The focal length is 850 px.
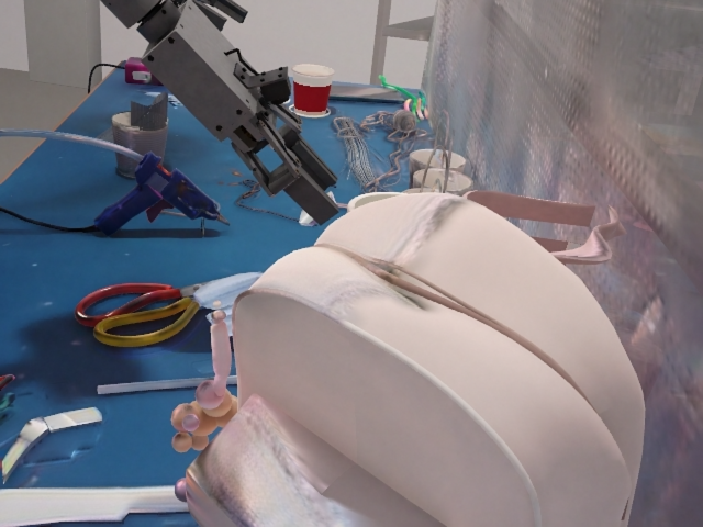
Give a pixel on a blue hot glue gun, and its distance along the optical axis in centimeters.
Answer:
(193,201), 95.6 centimeters

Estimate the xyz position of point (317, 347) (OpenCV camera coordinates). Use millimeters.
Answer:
(-17, 42, 428)

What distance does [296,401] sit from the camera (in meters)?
0.473

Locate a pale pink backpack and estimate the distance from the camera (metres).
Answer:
(389, 349), 0.379 metres

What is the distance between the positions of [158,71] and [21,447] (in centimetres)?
30.9

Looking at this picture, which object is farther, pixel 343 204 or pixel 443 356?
pixel 343 204

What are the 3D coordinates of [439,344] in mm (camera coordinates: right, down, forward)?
(40, 36, 382)

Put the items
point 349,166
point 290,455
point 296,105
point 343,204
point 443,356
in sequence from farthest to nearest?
point 296,105 → point 349,166 → point 343,204 → point 290,455 → point 443,356

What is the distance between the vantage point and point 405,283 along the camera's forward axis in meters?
0.407

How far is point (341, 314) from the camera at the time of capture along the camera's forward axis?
393mm

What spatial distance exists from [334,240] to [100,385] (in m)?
0.316

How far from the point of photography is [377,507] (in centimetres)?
42.8

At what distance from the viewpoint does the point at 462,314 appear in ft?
1.313

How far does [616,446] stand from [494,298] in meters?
0.090

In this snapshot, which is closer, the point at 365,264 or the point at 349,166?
the point at 365,264

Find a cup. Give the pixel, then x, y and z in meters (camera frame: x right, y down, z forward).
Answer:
(312, 103), at (-0.066, -0.269, 1.423)

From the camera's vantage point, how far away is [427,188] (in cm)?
99.6

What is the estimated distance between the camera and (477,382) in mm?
375

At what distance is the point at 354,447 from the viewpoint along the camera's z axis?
1.472 ft

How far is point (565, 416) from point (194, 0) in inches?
46.29

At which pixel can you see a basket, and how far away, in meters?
(416, 191), 0.992 meters
